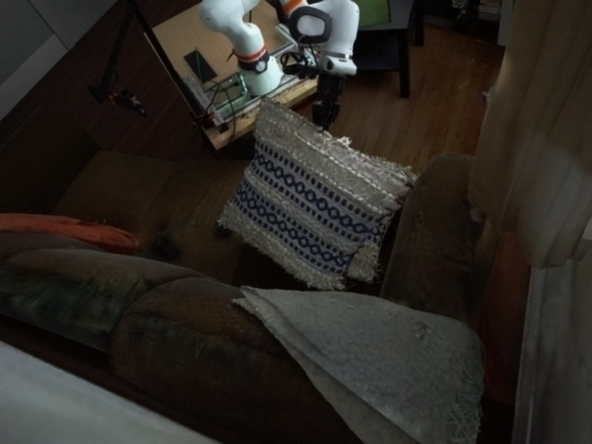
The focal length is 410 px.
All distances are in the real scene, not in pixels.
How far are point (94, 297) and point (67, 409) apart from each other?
70.4cm

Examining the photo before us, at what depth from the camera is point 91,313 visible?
1.07 metres

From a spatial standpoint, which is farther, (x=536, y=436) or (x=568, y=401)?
(x=536, y=436)

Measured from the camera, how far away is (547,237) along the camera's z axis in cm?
84.6

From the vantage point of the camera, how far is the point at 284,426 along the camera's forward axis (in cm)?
85.2

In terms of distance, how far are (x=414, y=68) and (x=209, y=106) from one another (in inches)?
60.89

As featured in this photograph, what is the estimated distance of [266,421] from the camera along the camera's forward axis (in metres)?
0.87

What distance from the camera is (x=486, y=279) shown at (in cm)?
107.3

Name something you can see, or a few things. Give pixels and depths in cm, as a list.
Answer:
- light grey blanket [427, 372]: 80.5 cm

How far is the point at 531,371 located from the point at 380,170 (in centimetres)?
88.6

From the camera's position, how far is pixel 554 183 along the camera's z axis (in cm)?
76.2

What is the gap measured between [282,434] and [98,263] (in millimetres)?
754

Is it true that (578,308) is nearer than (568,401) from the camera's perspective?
No

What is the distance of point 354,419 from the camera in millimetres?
731

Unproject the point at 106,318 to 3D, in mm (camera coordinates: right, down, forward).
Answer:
(-492, 252, 1066)

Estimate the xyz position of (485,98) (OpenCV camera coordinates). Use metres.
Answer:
(1.071, -0.700, 2.277)

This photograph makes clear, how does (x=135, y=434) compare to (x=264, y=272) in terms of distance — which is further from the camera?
(x=264, y=272)

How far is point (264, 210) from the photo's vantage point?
50.24 inches
